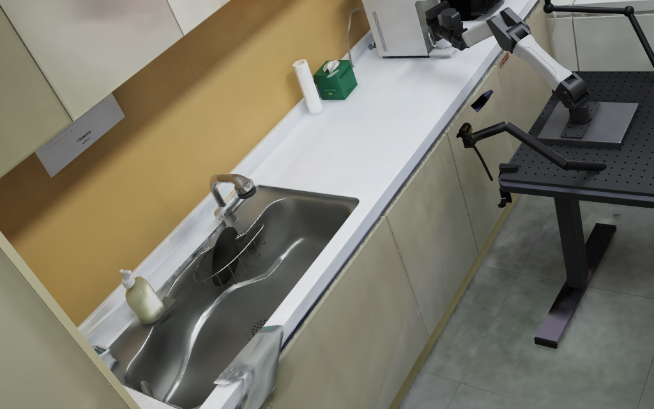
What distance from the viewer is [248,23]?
2470 mm

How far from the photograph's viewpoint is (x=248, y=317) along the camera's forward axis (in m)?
2.235

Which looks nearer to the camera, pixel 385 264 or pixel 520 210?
pixel 385 264

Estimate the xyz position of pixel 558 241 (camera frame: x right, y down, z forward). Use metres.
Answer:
(1.001, 0.162, 2.950)

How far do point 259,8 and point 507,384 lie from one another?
5.393 feet

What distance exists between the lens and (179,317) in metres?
2.181

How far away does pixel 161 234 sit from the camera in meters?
2.265

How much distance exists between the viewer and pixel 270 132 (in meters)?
2.621

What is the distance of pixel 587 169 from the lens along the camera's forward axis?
78.55 inches

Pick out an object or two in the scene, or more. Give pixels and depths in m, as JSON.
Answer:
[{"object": "faucet", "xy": [225, 211], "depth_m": 2.276}, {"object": "cabinet door", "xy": [418, 235], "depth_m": 2.400}, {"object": "grey cloth", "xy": [260, 387], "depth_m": 1.774}, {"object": "soap bottle", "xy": [140, 287], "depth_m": 2.000}, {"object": "green tissue box", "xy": [336, 73], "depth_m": 2.685}, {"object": "white paper towel roll", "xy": [313, 107], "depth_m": 2.700}]

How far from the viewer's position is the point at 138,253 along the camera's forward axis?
86.59 inches

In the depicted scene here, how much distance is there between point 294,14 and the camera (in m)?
2.663

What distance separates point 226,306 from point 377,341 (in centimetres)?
52.2

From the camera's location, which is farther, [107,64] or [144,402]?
[144,402]

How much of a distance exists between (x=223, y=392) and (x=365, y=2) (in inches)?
67.30

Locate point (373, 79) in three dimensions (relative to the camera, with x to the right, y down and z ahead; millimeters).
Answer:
(190, -512, 2797)

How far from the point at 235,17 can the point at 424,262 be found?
1103 millimetres
